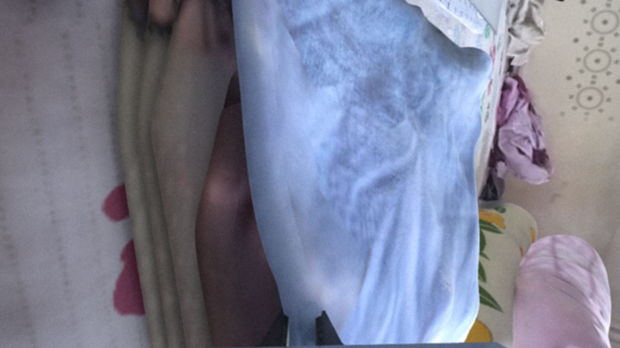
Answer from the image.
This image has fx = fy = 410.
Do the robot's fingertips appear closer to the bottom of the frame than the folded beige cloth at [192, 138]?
yes
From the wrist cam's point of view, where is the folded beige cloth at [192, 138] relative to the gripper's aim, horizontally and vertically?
4.2 centimeters left, 6.6 centimeters up
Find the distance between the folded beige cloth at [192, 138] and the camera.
about 15.9 centimeters
